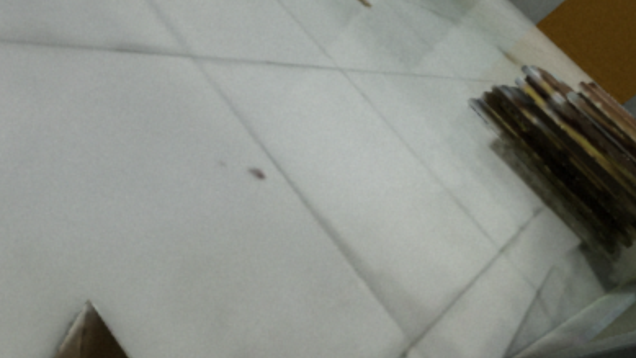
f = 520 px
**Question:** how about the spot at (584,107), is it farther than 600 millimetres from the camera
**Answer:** Yes

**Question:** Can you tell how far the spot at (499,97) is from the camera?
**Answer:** 1147 millimetres

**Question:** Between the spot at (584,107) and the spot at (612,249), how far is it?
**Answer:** 257 millimetres

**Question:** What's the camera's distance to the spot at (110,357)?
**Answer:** 212 millimetres

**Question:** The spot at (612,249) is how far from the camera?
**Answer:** 1059 millimetres

